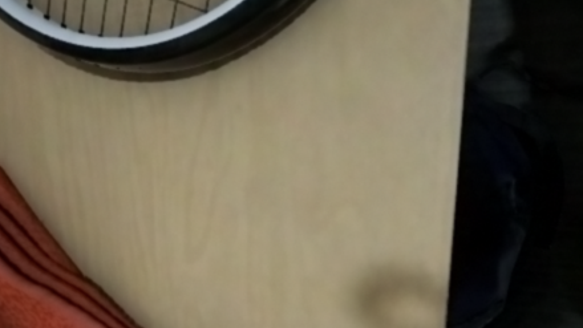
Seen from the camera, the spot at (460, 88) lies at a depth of 17.1 cm.
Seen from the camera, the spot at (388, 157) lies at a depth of 18.0 cm.
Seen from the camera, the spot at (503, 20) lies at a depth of 84.6 cm.
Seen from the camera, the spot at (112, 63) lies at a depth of 21.0 cm.
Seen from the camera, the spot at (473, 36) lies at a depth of 86.6 cm.
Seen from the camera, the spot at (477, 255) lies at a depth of 69.7 cm.
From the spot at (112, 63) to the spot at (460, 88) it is 15.3 cm.
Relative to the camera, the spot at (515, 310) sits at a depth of 79.6 cm.
